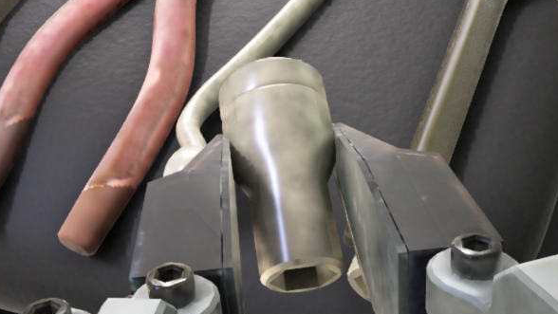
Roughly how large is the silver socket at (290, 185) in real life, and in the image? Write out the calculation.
Real span: about 4.4 cm
Opposite edges: (262, 58), (313, 289)
Span in pixels = sqrt((313 - 262)^2 + (289 - 58)^2) = 237 px
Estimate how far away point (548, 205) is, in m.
0.214
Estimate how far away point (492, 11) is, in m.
0.232
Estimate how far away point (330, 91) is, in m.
0.229
